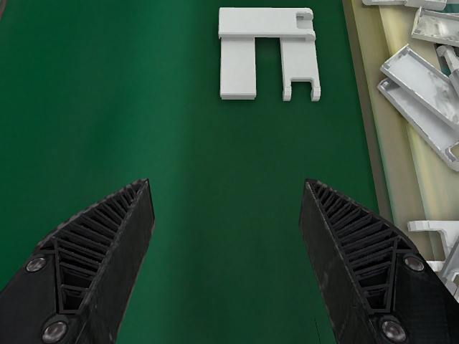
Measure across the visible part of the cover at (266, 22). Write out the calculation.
Real span ≈ 8.5 cm
Opposite edges: (218, 21), (296, 24)
Apparent span = √((296 − 218)² + (24 − 21)²) = 78 px
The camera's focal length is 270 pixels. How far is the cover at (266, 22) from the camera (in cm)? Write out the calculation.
Distance from the camera = focal length × real span ÷ apparent span = 270 × 8.5 ÷ 78 = 29.4 cm
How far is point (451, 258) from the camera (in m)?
0.195
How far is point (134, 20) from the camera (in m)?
0.326
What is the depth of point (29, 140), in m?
0.275
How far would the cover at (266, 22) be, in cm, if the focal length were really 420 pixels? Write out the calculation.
Distance from the camera = focal length × real span ÷ apparent span = 420 × 8.5 ÷ 78 = 45.8 cm
